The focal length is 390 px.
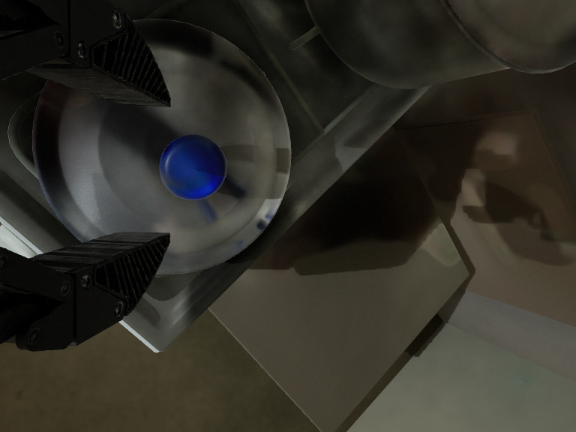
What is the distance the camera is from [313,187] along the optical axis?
36.3cm

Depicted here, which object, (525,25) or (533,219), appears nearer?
(525,25)

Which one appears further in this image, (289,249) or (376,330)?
(376,330)

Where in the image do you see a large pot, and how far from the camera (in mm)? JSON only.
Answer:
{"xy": [439, 52], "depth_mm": 256}

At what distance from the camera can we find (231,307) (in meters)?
0.706

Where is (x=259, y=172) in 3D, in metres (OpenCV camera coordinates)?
(-0.022, -0.033, 0.296)

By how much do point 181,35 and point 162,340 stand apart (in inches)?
9.18

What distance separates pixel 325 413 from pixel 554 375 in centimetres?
88.4

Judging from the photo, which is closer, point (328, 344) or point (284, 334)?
point (284, 334)

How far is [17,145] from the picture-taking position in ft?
0.846

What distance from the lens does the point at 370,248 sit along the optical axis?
32.86 inches

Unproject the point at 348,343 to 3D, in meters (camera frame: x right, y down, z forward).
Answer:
(0.131, 0.277, 0.838)

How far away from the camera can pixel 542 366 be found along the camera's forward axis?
4.195ft

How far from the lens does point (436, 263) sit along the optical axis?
0.929 m

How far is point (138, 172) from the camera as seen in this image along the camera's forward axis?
25.0cm

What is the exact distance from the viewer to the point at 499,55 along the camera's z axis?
8.94 inches

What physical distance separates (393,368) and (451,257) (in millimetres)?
800

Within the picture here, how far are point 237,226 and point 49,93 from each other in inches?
5.87
